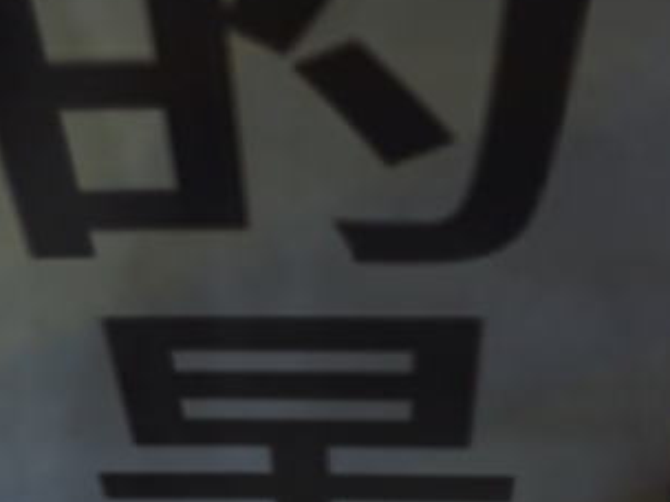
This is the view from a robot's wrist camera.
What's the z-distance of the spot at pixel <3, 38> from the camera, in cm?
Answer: 2.7 cm.
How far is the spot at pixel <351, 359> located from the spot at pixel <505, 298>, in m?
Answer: 0.007 m.
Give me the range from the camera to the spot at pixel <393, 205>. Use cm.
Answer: 3.0 cm.
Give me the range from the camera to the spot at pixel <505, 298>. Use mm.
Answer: 32 mm.
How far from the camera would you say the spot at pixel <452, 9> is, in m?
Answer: 0.026 m.
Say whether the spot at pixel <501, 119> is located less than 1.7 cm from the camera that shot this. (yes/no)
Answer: No.
